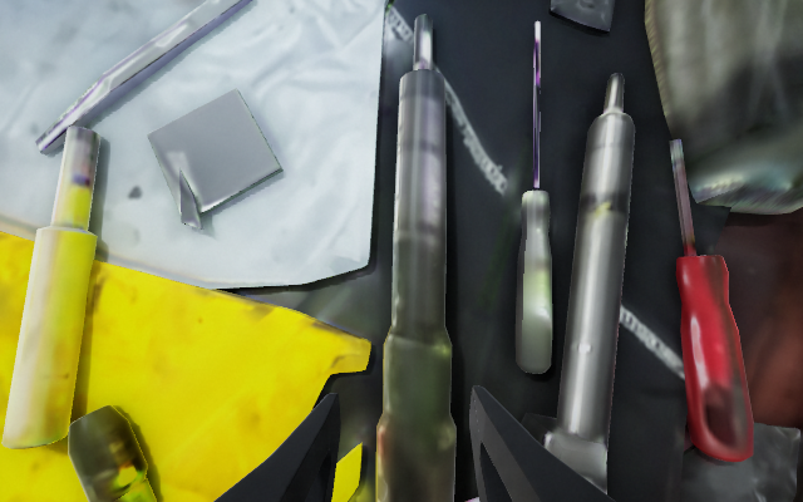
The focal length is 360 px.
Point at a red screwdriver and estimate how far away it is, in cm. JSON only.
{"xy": [705, 330], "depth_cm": 13.7}
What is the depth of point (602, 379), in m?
0.126
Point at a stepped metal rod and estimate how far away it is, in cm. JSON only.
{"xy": [412, 383], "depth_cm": 12.4}
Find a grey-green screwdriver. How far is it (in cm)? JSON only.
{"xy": [532, 261], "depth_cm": 13.7}
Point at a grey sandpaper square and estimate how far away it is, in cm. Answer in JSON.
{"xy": [228, 162], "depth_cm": 14.3}
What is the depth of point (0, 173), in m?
0.147
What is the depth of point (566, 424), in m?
0.129
